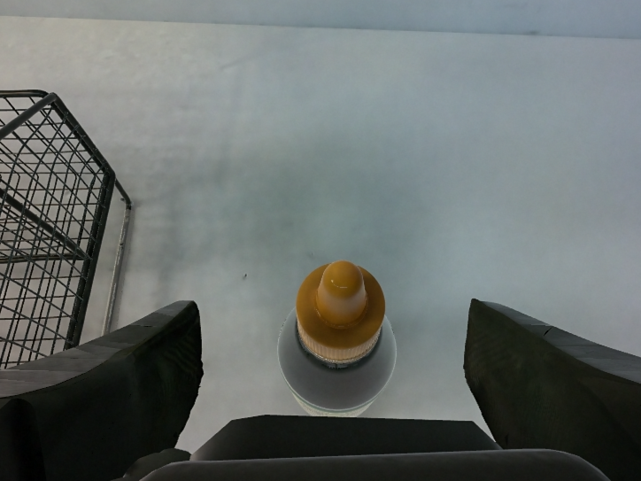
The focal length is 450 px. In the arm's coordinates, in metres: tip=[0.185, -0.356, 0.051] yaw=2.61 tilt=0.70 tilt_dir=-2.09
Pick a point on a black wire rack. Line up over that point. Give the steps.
Black wire rack: at (84, 277)
Spot straight below the gripper: (332, 368)
Gap right in the picture ≈ -0.145 m
Gap up in the picture ≈ 0.063 m
Picture right, in the arm's axes = (cos(yaw), sin(yaw)) = (cos(2.61), sin(2.61)) = (-0.862, 0.507)
Picture up, in the arm's axes = (-sin(yaw), cos(yaw)) = (-0.507, -0.862)
Move = gap right * picture right + gap up * picture up = -0.145 * (-0.862, 0.507) + 0.063 * (-0.507, -0.862) = (0.093, -0.128) m
New position = tip + move = (0.185, -0.356) + (0.093, -0.128) = (0.278, -0.484) m
Length of the move = sqrt(0.093^2 + (-0.128)^2) = 0.158 m
Lined up to begin with (within 0.02 m)? 0.158 >= 0.02, so no
